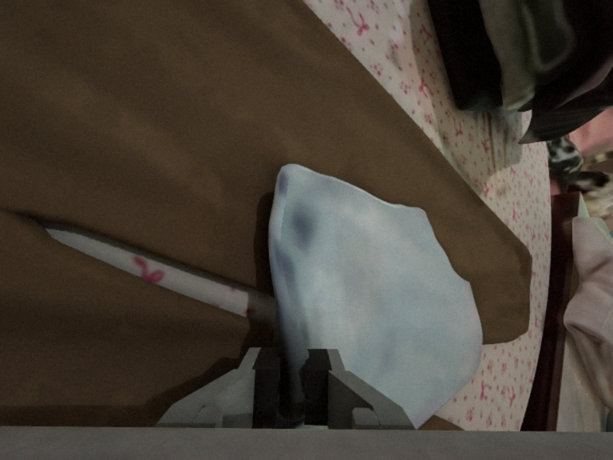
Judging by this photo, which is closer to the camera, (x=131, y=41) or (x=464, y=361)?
(x=131, y=41)

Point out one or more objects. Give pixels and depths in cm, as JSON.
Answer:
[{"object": "folded black trousers", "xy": [467, 23], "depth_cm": 23.3}, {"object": "folded grey green shirt", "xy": [498, 25], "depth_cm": 21.5}]

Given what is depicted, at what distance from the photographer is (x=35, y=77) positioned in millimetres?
82

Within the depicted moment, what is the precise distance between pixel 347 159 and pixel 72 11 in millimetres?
174

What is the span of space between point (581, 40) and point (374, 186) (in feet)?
0.873

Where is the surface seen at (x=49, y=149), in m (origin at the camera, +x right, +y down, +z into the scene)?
(-0.116, -0.036, 0.082)

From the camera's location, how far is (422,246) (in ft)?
0.567

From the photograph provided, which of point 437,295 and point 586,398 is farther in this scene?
point 586,398

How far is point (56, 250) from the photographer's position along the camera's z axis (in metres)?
0.080

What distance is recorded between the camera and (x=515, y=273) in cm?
27.7

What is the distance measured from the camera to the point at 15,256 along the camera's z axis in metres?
0.074

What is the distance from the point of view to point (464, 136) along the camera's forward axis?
27.1 cm

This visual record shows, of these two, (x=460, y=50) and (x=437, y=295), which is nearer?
(x=437, y=295)

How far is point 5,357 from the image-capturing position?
74mm

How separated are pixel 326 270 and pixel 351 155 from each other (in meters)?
0.109

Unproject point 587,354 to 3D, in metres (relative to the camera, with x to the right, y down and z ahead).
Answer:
(0.507, 0.225, 0.330)

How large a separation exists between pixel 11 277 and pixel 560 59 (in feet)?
1.502

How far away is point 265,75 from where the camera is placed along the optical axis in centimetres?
13.3
